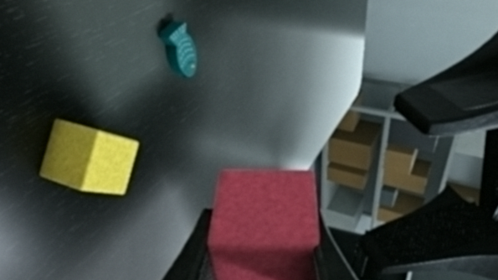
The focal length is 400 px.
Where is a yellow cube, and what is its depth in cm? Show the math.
Location: (110, 166)
Opposite edges: (80, 189), (97, 130)
Apparent size = √((97 − 80)² + (189 − 130)²) = 61 px
True size ≈ 3.4 cm
Distance = focal length × true size ÷ apparent size = 400 × 3.4 ÷ 61 = 22.3 cm
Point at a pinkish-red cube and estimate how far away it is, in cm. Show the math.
Location: (250, 222)
Opposite edges: (208, 236), (319, 236)
Apparent size = 319 − 208 = 111 px
True size ≈ 3.4 cm
Distance = focal length × true size ÷ apparent size = 400 × 3.4 ÷ 111 = 12.3 cm
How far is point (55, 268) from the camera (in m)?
0.256
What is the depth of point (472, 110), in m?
0.133
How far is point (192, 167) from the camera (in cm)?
37.0
